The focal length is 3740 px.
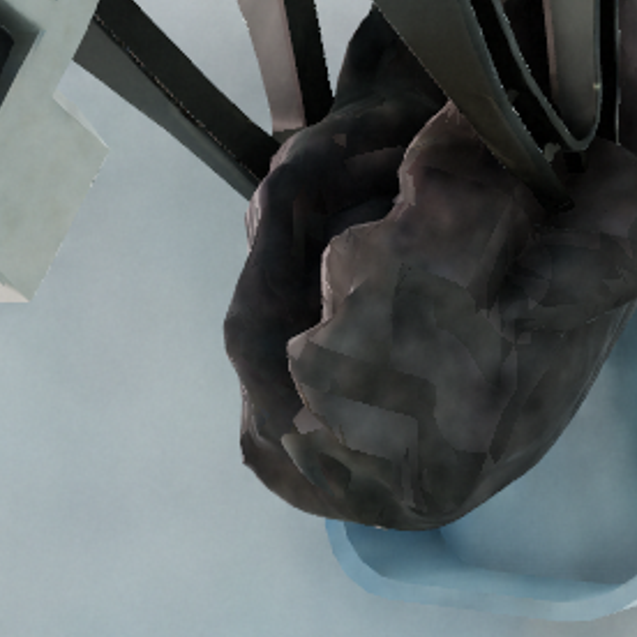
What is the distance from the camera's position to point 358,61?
0.588 m

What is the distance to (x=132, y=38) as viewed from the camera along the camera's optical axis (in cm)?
56.8

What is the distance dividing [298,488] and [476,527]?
0.178 feet

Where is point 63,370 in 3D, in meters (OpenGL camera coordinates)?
(-0.046, -0.009, -0.681)

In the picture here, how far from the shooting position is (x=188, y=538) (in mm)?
675

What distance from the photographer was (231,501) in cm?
67.5

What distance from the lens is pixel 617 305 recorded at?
1.809 ft

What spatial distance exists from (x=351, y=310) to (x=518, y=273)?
26 millimetres

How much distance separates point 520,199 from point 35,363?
0.153m

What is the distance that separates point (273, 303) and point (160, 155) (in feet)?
0.391

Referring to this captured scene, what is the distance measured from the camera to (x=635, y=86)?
57.4cm

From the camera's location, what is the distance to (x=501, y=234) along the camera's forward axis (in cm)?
55.2

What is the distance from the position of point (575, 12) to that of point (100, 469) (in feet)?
0.530

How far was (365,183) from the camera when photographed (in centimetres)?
57.2

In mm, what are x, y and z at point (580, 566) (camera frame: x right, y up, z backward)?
(42, -40, -599)

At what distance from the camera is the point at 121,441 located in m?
0.679

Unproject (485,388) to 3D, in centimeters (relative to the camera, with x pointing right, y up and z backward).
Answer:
(2.5, -1.0, -55.4)
